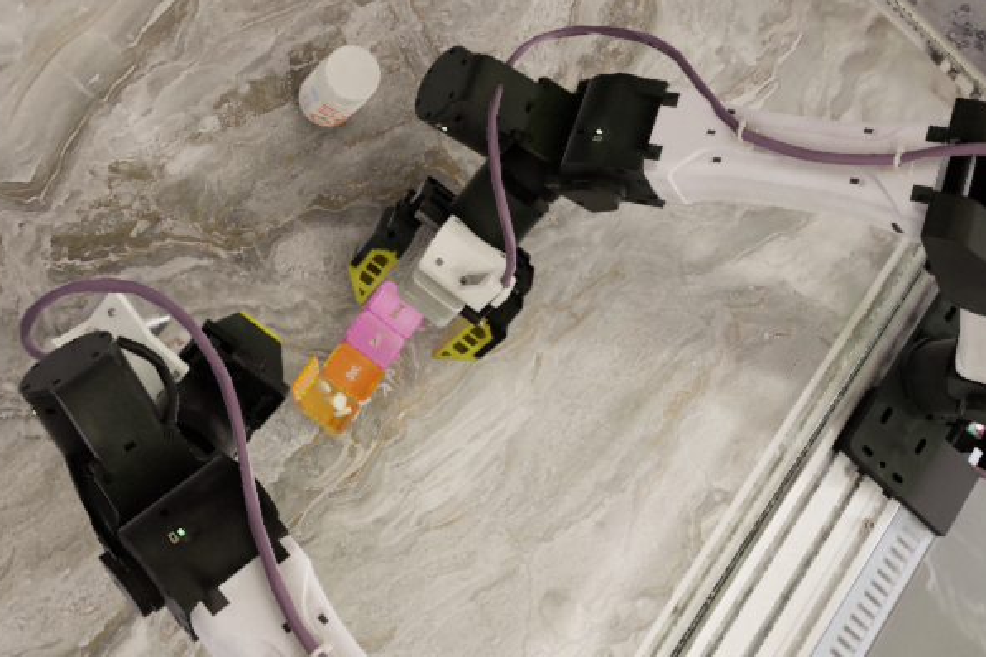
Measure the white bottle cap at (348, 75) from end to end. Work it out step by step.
Actual size ≈ 4.2 cm
Edges: (329, 95), (370, 54)
Size in pixels = √((370 - 329)² + (95 - 54)²) = 58 px
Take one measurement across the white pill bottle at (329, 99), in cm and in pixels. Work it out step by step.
Actual size ≈ 4.1 cm
Edges: (307, 77), (347, 117)
Size in pixels = √((347 - 307)² + (117 - 77)²) = 57 px
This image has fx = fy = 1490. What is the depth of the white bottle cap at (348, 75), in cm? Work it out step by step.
Depth = focal length × actual size / size in pixels = 1490 × 4.2 / 58 = 107.9 cm
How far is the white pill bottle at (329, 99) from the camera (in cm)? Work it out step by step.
Depth = focal length × actual size / size in pixels = 1490 × 4.1 / 57 = 107.2 cm
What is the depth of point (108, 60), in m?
1.085
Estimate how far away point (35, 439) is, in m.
1.017
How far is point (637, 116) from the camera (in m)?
0.947
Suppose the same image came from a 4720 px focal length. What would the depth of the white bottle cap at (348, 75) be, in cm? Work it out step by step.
Depth = focal length × actual size / size in pixels = 4720 × 4.2 / 58 = 341.8 cm
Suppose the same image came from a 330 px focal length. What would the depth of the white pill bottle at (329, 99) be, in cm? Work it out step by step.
Depth = focal length × actual size / size in pixels = 330 × 4.1 / 57 = 23.7 cm
